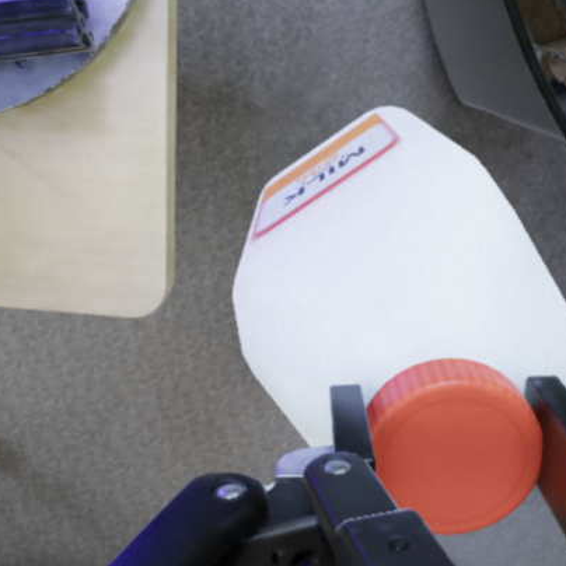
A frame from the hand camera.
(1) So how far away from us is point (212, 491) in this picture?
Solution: roughly 116 millimeters
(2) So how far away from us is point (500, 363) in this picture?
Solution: roughly 162 millimeters
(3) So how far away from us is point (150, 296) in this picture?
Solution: roughly 444 millimeters
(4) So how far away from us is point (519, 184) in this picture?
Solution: roughly 1130 millimeters
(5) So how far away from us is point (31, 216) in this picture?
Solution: roughly 435 millimeters
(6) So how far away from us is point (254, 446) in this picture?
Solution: roughly 1289 millimeters
